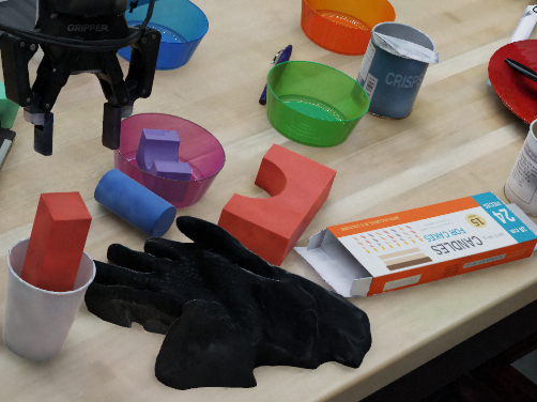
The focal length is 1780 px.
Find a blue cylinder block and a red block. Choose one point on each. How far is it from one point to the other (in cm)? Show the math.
Blue cylinder block: pixel (138, 207), depth ≈ 176.1 cm
Red block: pixel (60, 258), depth ≈ 153.1 cm
Difference in the image plane ≈ 7.3 cm
Depth difference = 176.1 - 153.1 = 23.0 cm
Straight-line distance = √(difference in the image plane² + depth difference²) = √(7.3² + 23.0²) = 24.1 cm
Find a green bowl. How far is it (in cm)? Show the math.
Position in the image: (304, 89)
Edge pixels: (266, 89), (360, 120)
Span in the image = √((360 - 266)² + (120 - 89)²) = 99 px
Actual span ≈ 10.9 cm
Distance = focal length · actual span / span in the image = 1780 · 10.9 / 99 = 196.0 cm
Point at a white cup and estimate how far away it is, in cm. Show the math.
Position in the image: (37, 318)
Edge pixels: (6, 293), (78, 310)
Span in the image = √((78 - 6)² + (310 - 293)²) = 74 px
Actual span ≈ 6.4 cm
Distance = focal length · actual span / span in the image = 1780 · 6.4 / 74 = 153.9 cm
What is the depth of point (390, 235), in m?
1.834
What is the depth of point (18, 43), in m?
1.446
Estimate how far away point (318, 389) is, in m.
1.654
